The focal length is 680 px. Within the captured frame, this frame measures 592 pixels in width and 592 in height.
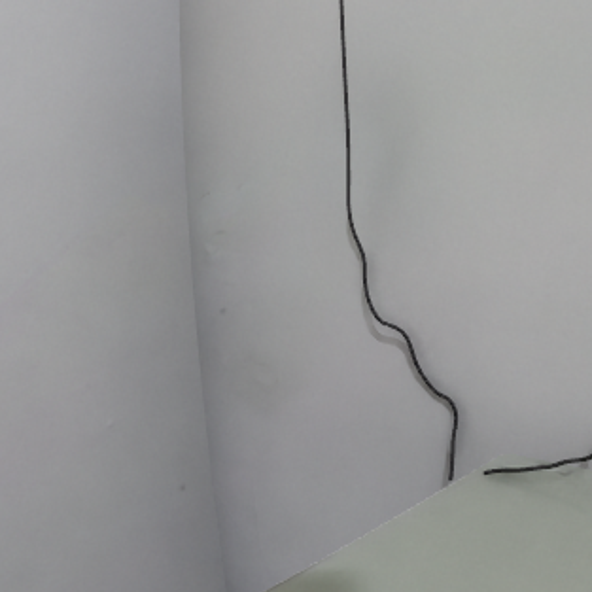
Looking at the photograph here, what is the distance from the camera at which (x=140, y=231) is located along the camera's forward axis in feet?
2.44

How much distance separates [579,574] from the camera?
12.39 inches

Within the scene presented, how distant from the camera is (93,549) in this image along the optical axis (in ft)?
2.30

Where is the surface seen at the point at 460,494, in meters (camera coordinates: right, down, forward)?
(0.112, 0.133, 0.436)

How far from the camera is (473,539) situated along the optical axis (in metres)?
0.37

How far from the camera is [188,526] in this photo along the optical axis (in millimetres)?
795

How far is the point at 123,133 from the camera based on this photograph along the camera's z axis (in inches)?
28.50

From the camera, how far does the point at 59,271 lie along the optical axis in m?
0.68

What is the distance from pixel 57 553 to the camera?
2.195 ft

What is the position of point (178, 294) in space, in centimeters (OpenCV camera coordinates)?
(-13.6, -0.4, 78.3)

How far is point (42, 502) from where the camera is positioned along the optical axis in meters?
0.66

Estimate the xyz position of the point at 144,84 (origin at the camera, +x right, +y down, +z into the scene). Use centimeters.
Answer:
(-17.1, -24.4, 73.9)
